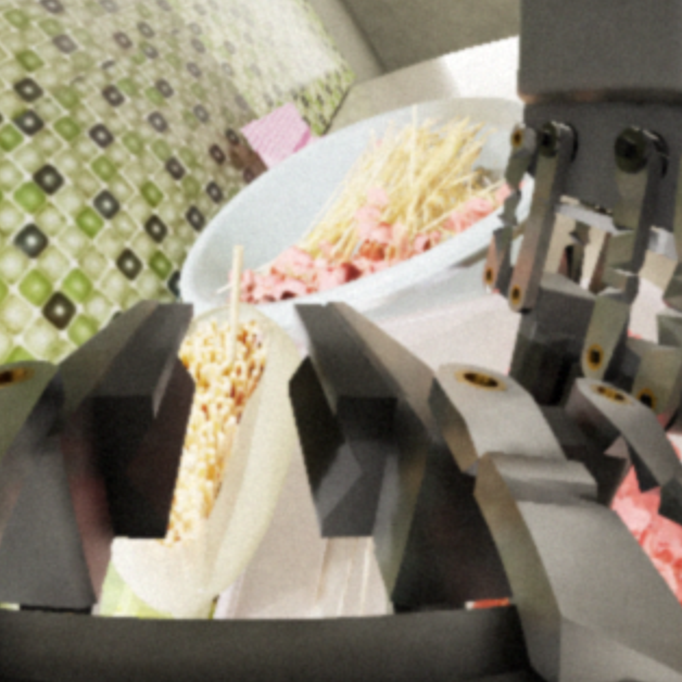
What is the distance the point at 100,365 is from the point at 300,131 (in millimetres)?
871

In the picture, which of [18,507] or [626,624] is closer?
[626,624]

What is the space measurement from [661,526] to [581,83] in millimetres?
147

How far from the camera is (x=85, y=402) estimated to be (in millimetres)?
49

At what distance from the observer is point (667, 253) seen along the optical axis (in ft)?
0.289

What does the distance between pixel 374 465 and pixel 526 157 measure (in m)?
0.120

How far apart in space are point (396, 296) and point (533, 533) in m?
0.241

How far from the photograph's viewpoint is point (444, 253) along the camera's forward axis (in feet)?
0.853

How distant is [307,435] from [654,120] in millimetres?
101

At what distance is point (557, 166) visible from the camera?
118mm

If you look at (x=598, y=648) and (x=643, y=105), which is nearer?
(x=598, y=648)

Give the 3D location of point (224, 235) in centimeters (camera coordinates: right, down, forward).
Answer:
(-11.4, -11.2, 48.8)

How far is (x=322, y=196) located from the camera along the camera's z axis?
21.55 inches

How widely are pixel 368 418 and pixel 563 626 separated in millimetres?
41

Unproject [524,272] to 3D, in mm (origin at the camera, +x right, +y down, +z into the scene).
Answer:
(53, -22, 136)

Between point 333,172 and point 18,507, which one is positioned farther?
point 333,172

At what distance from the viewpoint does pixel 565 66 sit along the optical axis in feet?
0.338

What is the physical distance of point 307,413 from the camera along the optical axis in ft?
0.298

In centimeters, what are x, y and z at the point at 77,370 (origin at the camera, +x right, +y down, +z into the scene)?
(-3.4, 0.2, 5.7)

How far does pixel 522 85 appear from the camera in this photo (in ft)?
0.411

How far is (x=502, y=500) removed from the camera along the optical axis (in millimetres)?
31

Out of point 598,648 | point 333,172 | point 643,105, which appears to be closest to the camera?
point 598,648

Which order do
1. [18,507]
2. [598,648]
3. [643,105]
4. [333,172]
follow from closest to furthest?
1. [598,648]
2. [18,507]
3. [643,105]
4. [333,172]
